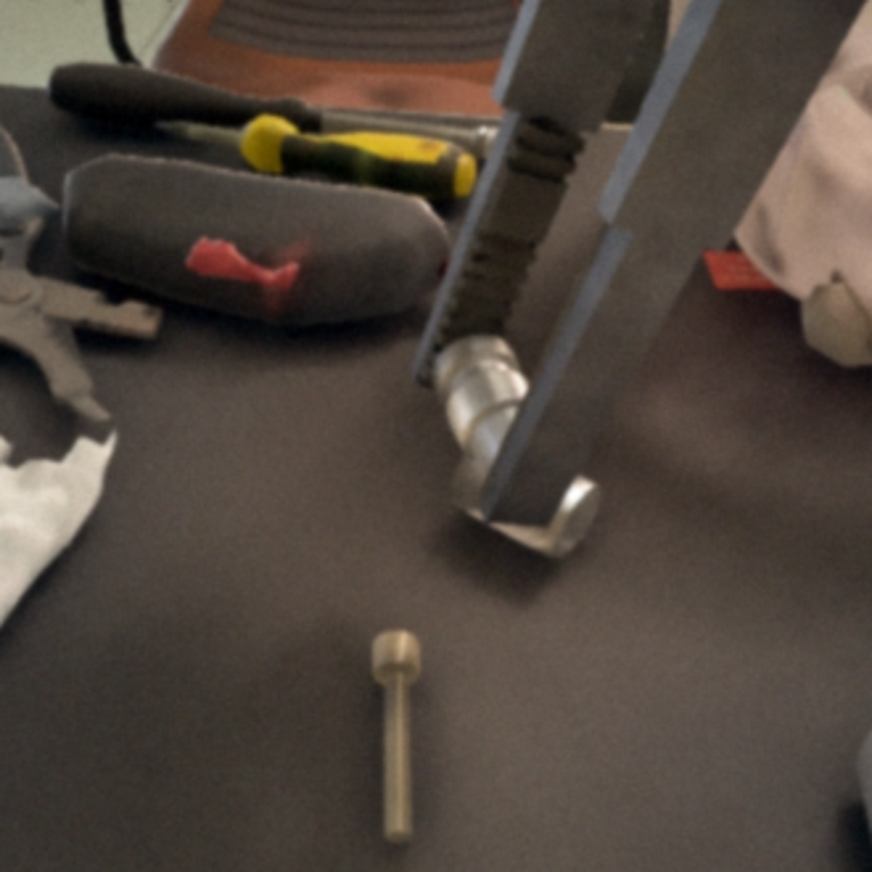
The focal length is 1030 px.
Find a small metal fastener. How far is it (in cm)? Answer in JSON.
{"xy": [397, 683], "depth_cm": 19.5}
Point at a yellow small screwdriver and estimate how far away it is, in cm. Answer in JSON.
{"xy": [418, 175], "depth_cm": 33.0}
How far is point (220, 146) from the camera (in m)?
0.369
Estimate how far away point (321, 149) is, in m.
0.337
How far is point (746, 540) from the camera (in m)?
0.236
